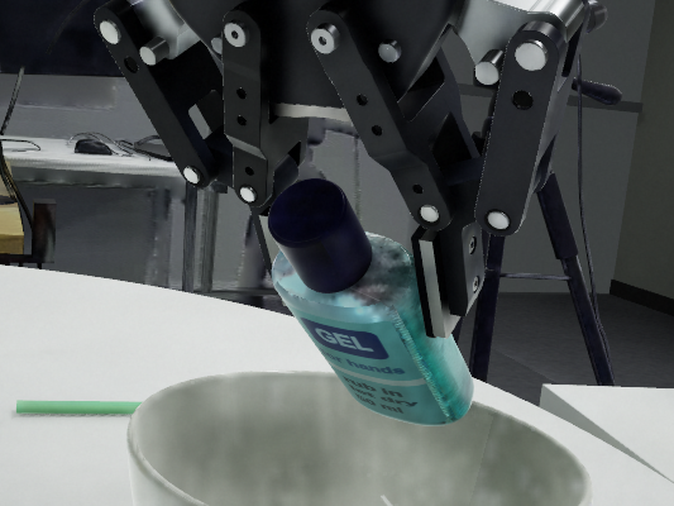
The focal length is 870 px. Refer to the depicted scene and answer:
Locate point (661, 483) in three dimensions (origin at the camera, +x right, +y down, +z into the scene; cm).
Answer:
(18.4, 13.1, 49.9)

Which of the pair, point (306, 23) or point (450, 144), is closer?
point (306, 23)

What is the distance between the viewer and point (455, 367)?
0.952 ft

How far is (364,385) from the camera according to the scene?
0.970ft

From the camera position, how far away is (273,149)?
0.822ft

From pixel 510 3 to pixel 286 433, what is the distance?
21.4 cm

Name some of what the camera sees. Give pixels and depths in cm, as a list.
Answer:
- small teal bottle (390, 321): 25.0 cm

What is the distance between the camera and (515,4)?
0.630 ft

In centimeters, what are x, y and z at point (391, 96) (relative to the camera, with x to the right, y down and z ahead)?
(1.3, -3.8, 21.3)

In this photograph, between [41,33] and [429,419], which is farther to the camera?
[41,33]

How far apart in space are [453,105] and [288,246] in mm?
58

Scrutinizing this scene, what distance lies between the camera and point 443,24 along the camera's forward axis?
20.1cm

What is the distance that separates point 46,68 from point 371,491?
1.347 m

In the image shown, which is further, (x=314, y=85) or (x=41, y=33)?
(x=41, y=33)

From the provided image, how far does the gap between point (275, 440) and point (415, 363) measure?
103 mm

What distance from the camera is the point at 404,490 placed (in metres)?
0.353

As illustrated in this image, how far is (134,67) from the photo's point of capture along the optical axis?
0.253 metres

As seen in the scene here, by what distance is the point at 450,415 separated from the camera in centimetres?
30.4
